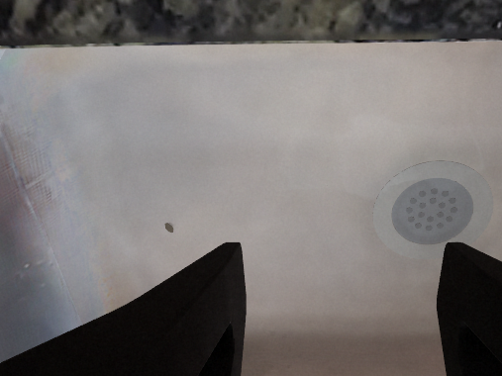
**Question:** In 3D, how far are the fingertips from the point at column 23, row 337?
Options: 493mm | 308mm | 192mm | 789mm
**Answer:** 308mm

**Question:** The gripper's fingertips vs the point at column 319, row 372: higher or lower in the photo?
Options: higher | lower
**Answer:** higher

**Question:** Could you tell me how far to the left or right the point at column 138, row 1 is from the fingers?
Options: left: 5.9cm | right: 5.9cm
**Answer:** left: 5.9cm

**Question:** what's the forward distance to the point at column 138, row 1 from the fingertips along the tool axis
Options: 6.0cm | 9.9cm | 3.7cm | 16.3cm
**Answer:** 9.9cm

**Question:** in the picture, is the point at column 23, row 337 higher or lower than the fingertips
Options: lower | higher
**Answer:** lower

